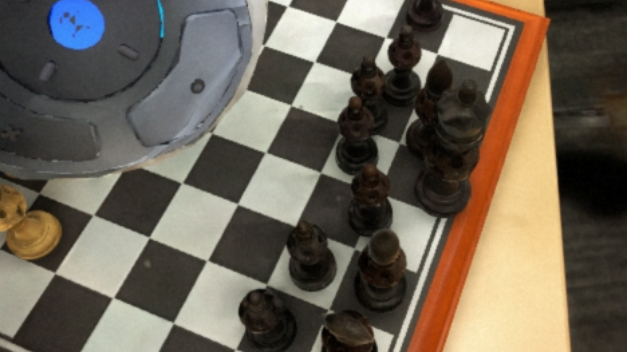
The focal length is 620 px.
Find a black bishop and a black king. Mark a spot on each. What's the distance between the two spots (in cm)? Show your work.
Black bishop: at (374, 281), depth ≈ 31.6 cm
Black king: at (445, 171), depth ≈ 33.8 cm
Offset across the image ≈ 6.7 cm
Depth offset = 33.8 − 31.6 = 2.2 cm
Total distance = √(offset across the image² + depth offset²) = √(6.7² + 2.2²) = 7.1 cm
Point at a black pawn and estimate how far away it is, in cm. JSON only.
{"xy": [394, 90], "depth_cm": 41.9}
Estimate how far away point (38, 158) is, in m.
0.127
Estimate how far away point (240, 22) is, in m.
0.138
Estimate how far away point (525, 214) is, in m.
0.411
